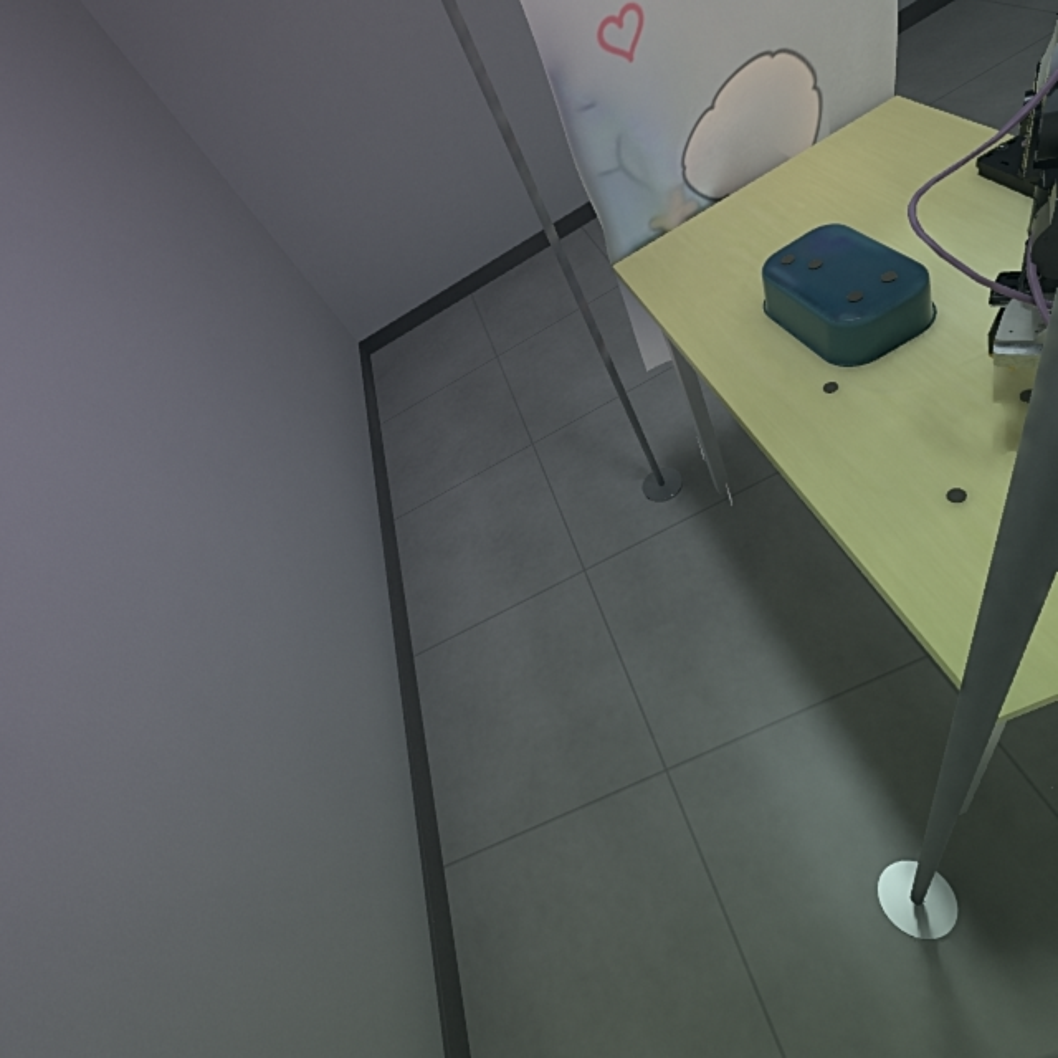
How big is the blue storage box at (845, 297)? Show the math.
Real size ≈ 24.5 cm
Edges: (767, 257), (918, 335)
Size in pixels = √((918 − 767)² + (335 − 257)²) = 170 px
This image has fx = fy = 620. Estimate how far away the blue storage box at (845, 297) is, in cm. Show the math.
Depth = focal length × real size / size in pixels = 620 × 24.5 / 170 = 89.4 cm
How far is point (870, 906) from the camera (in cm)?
110.5
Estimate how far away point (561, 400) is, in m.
2.250
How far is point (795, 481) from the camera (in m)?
0.793
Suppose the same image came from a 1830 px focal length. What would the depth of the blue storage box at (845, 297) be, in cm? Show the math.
Depth = focal length × real size / size in pixels = 1830 × 24.5 / 170 = 263.7 cm
